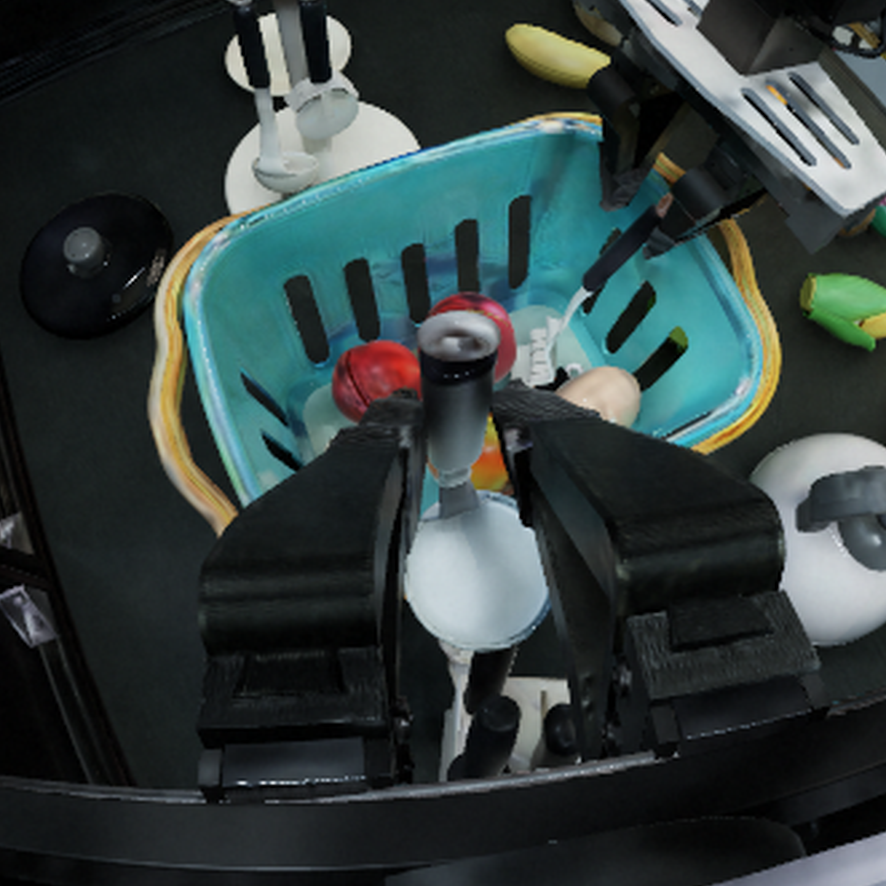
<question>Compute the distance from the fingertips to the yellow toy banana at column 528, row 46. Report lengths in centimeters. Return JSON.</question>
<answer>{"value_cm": 44.4}</answer>
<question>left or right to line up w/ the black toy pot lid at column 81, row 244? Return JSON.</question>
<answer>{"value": "left"}</answer>
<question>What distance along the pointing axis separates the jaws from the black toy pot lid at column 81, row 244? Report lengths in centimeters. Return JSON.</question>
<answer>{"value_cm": 29.9}</answer>
